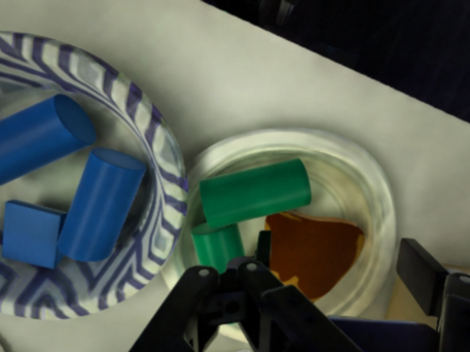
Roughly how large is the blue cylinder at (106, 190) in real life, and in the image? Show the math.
Real size ≈ 6.5 cm
Edge pixels: (81, 261), (121, 151)
Size in the image = √((121 − 81)² + (261 − 151)²) = 117 px
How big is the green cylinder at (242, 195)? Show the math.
Real size ≈ 6.0 cm
Edge pixels: (202, 205), (309, 180)
Size in the image = √((309 − 202)² + (205 − 180)²) = 110 px
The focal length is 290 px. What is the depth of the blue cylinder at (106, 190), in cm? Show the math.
Depth = focal length × real size ÷ size in the image = 290 × 6.5 ÷ 117 = 16.1 cm
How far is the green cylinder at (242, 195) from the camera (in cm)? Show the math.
Depth = focal length × real size ÷ size in the image = 290 × 6.0 ÷ 110 = 15.8 cm
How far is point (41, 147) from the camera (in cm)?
14.4
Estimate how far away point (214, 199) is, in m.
0.153
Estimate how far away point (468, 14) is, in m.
0.850
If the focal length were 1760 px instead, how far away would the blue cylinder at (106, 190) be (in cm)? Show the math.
Depth = focal length × real size ÷ size in the image = 1760 × 6.5 ÷ 117 = 97.8 cm
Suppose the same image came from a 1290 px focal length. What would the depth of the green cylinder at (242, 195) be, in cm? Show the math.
Depth = focal length × real size ÷ size in the image = 1290 × 6.0 ÷ 110 = 70.4 cm
